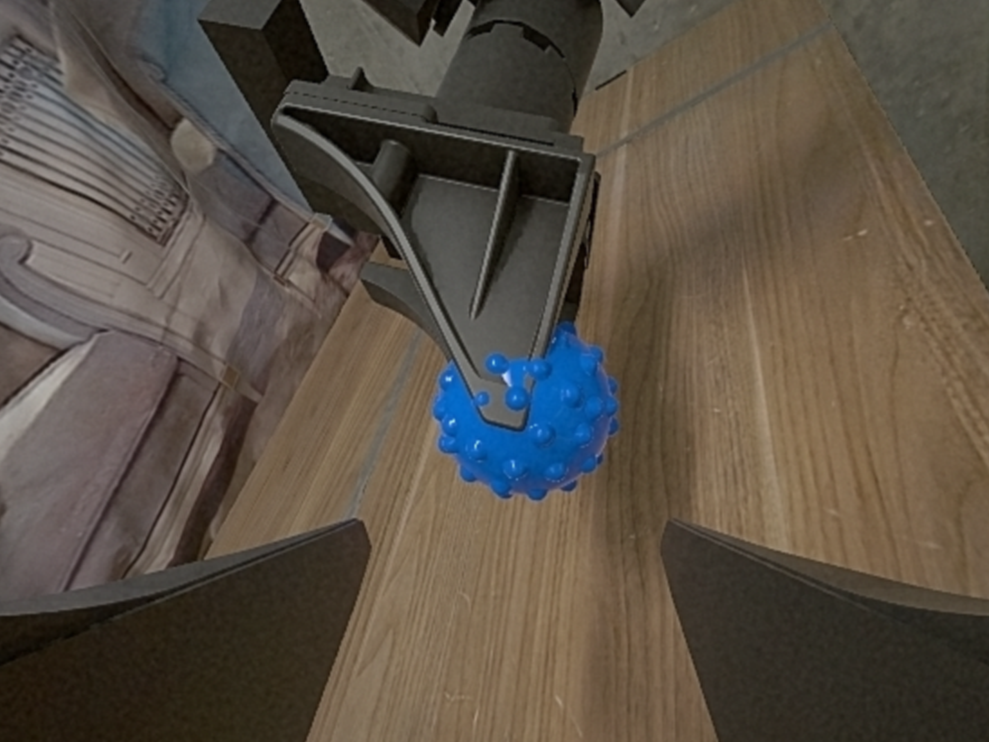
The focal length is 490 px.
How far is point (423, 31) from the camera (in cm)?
19.8
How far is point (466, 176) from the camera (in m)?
0.154
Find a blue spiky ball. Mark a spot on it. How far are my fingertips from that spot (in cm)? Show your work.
Where the fingertips would meet: pixel (514, 533), depth: about 12.2 cm
Blue spiky ball: pixel (554, 425), depth: about 13.8 cm
Ahead = object depth - fingertip depth = 13.8 - 12.2 = 1.6 cm
Right of the fingertips: about 1.1 cm
Down from the fingertips: about -2.7 cm
Straight-line distance = sqrt(ahead^2 + right^2 + down^2) = sqrt(1.6^2 + 1.1^2 + (-2.7)^2) = 3.3 cm
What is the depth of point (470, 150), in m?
0.144
